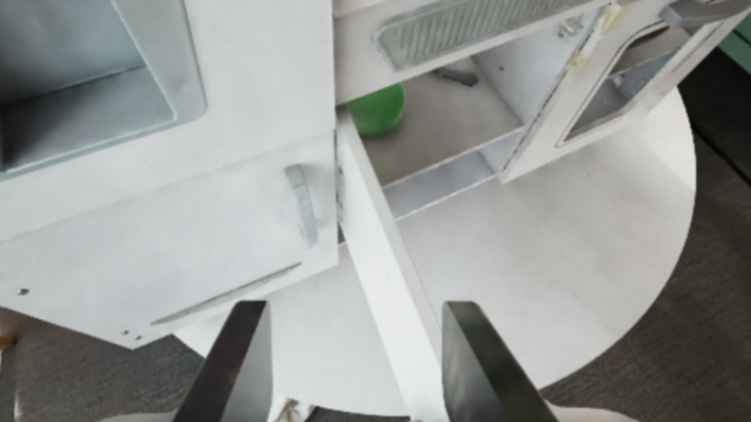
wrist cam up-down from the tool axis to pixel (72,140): Up 3 centimetres
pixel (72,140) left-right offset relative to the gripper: Left 13 centimetres
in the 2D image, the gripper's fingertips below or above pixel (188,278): Below
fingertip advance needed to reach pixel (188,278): 29 centimetres
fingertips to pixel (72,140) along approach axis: 13 centimetres
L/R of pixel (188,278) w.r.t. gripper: Left
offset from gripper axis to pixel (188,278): Left 14 centimetres, then down 11 centimetres
